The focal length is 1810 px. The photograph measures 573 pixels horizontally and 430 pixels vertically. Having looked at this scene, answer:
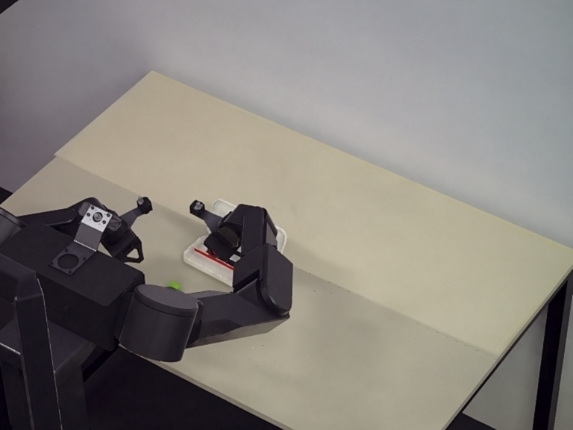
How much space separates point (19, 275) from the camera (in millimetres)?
2469

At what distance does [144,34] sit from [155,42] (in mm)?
37

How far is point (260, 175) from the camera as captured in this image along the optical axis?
4.265 m

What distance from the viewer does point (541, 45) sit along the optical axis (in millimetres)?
3858

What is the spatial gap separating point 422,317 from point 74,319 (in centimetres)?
90.2

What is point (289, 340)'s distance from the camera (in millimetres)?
3870

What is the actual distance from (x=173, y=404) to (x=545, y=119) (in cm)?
137.4

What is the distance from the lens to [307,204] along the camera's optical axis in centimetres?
418.7

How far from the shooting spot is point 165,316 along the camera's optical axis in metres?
3.226

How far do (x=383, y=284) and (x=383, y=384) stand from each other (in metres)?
0.298

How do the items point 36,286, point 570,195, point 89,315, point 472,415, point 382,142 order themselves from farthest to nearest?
point 472,415
point 382,142
point 570,195
point 89,315
point 36,286

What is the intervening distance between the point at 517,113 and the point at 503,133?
0.076 metres

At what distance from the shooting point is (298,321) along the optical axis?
12.831 ft

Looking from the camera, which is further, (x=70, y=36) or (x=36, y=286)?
(x=70, y=36)

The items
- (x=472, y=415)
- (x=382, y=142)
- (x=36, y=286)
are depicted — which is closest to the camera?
(x=36, y=286)

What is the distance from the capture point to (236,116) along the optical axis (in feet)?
14.524

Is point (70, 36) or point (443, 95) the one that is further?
point (70, 36)

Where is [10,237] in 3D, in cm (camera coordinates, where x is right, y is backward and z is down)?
(-52.0, -341.2, 4.1)

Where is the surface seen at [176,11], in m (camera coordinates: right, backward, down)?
(-0.272, -4.485, -0.503)

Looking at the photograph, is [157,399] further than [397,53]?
Yes

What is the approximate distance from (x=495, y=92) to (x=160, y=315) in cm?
113.8

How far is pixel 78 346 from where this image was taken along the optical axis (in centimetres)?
333.2

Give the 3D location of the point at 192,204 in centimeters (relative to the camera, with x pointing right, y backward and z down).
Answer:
(-20.2, -391.0, -2.2)
